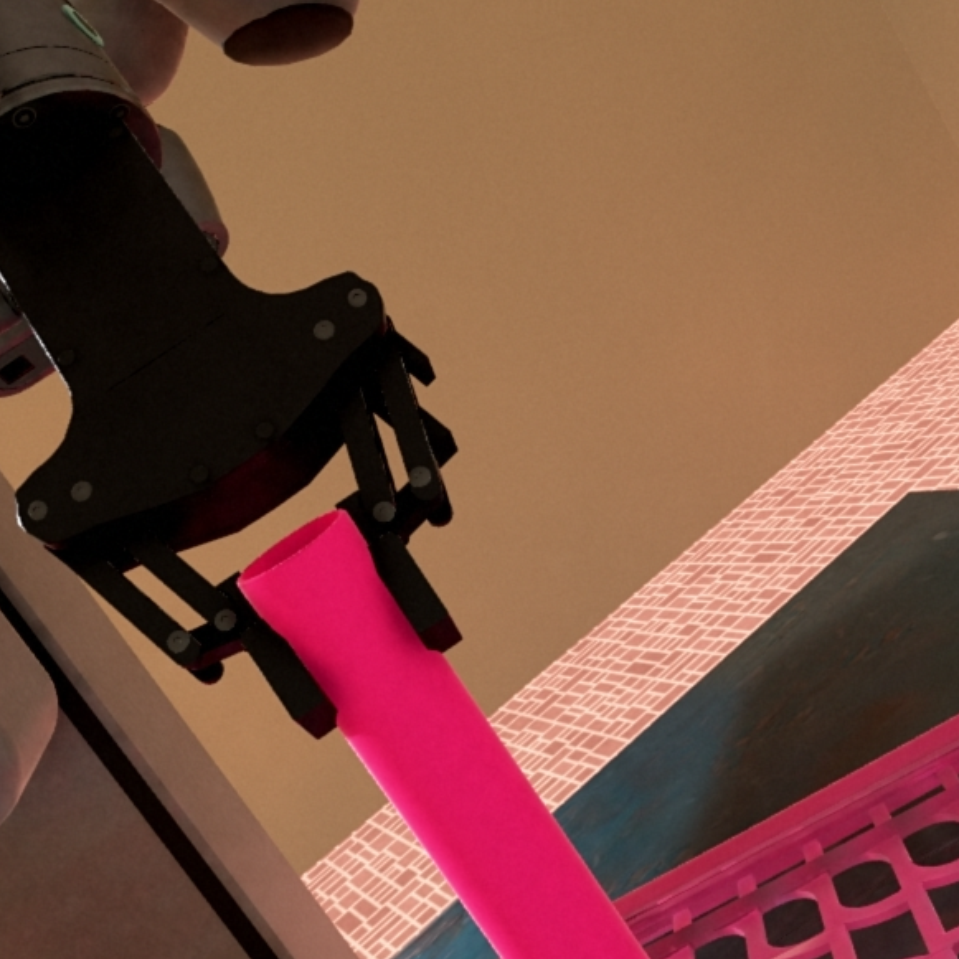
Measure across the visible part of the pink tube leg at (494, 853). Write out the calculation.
Real size ≈ 2.5 cm
Edges: (450, 884), (552, 815)
Size in the image = √((552 - 450)² + (884 - 815)²) = 123 px
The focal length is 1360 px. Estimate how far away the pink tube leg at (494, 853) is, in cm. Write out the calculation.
Depth = focal length × real size / size in the image = 1360 × 2.5 / 123 = 27.6 cm
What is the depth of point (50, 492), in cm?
28.0
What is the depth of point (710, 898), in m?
0.55
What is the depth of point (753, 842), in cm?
55.9
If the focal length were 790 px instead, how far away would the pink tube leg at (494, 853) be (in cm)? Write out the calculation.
Depth = focal length × real size / size in the image = 790 × 2.5 / 123 = 16.1 cm
